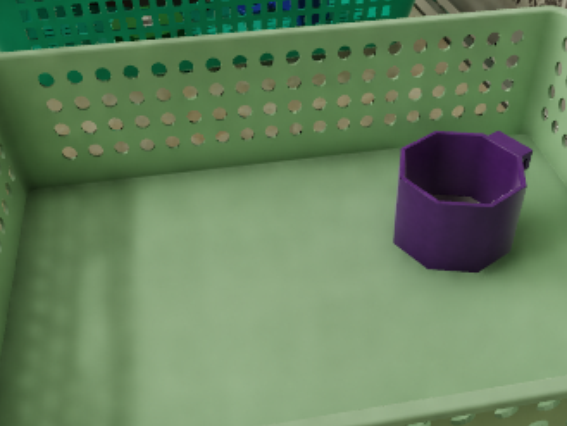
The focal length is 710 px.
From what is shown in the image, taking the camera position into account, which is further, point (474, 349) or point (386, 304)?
point (386, 304)

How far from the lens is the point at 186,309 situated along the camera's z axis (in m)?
0.350

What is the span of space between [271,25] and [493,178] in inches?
10.54

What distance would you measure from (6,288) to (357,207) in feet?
0.619

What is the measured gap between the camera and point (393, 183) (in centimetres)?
42.1

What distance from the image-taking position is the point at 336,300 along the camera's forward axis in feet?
1.150

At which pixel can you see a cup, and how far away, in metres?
(479, 176), 0.391 metres

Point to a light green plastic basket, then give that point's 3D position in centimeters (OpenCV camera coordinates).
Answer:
[369, 383], at (3.9, 7.6, 31.2)

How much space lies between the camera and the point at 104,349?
13.11 inches

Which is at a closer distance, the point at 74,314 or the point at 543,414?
the point at 543,414

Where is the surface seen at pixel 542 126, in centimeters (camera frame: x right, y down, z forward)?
(16.1, -5.3, 43.9)

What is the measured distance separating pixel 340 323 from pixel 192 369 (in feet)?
0.240

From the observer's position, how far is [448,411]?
207 millimetres

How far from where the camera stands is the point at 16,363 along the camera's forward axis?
329 mm

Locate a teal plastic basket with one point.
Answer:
(9, 4)

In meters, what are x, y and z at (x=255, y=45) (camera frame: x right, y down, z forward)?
(-0.014, -0.090, 0.397)

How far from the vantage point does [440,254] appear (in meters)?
0.356

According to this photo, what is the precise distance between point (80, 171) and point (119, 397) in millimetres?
161

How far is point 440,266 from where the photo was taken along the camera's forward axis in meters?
0.362

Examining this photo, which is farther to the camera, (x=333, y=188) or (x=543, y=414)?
(x=333, y=188)
